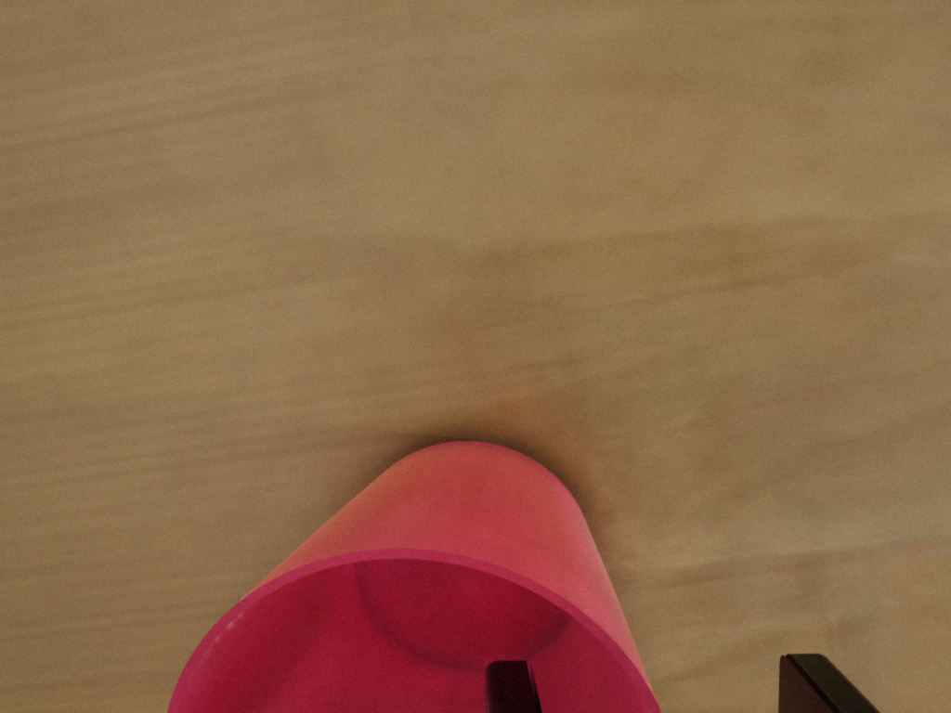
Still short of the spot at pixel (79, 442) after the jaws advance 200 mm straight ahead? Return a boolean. False
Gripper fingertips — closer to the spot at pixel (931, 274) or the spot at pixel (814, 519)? spot at pixel (814, 519)
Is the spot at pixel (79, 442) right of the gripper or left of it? left
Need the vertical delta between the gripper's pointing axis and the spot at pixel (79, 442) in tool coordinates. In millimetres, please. up: 30
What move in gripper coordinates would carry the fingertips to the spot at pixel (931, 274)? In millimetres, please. right: 68 / up: 70 / forward: 51
